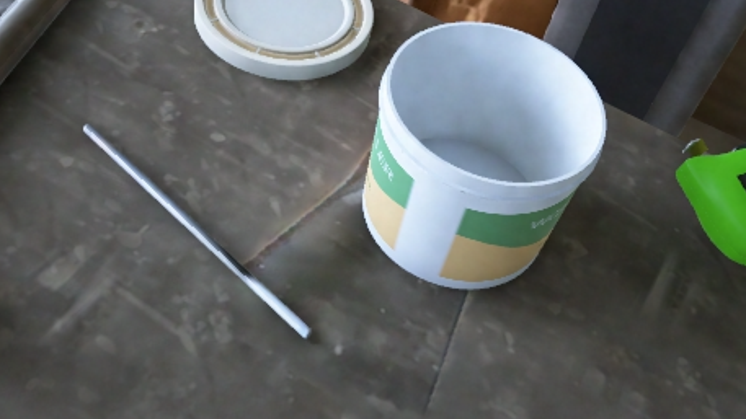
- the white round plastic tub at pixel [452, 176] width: 0.099 m.
